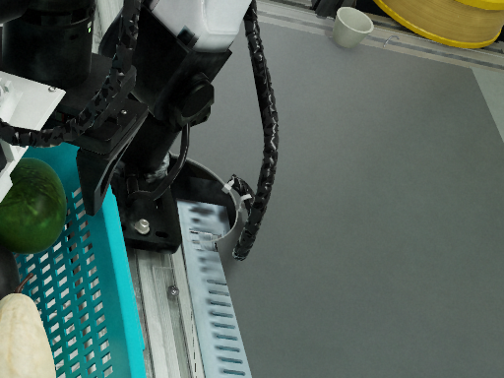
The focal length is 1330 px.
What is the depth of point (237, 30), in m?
0.98
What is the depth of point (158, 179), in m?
1.07
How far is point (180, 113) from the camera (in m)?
0.98
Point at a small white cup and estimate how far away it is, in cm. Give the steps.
Location: (345, 34)
Opposite edges: (334, 40), (362, 12)
Size in the image = √((362 - 334)² + (40 - 12)²) = 40 px
Physical size ≈ 4.2 cm
Distance = focal length × physical size / size in the image = 1330 × 4.2 / 40 = 139.7 cm
